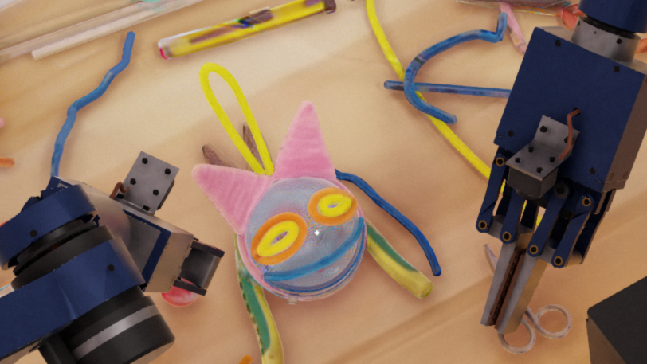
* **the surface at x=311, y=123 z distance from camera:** 6.8 feet
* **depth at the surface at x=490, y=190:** 6.6 feet
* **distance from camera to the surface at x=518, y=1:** 7.3 feet
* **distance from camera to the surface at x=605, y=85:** 6.5 feet
